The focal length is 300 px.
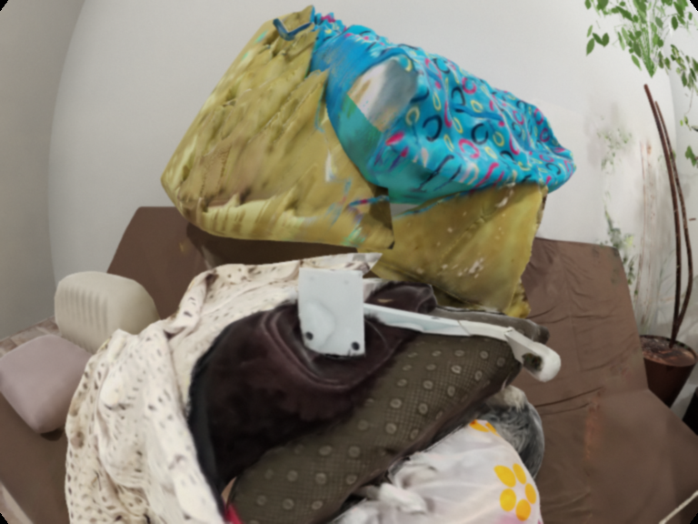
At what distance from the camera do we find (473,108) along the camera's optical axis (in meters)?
0.399

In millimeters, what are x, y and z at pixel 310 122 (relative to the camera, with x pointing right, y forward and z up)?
(-61, 431, 221)

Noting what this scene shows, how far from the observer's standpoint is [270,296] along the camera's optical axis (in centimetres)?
34.6

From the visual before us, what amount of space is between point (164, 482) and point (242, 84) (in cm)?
65.6

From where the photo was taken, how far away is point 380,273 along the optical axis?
58.3cm

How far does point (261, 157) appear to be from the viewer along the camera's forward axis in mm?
463

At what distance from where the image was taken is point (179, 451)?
0.597 ft

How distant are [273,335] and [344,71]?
328 mm

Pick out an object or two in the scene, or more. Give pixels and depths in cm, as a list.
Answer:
- rolled dotted quilt (383, 434): 20.9 cm
- white bracket (324, 286): 31.5 cm
- dark blanket (244, 400): 20.5 cm
- yellow bedding (263, 174): 50.2 cm

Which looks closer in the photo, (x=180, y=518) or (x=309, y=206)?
(x=180, y=518)

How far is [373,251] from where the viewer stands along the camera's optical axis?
21.20 inches

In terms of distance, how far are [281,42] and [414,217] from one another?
1.411 feet

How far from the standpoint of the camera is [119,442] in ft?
0.647

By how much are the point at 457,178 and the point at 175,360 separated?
405mm

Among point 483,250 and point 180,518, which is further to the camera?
point 483,250

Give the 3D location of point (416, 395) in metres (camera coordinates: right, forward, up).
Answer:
(0.059, 0.237, -0.117)

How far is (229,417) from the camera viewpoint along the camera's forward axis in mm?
206

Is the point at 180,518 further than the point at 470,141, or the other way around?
the point at 470,141
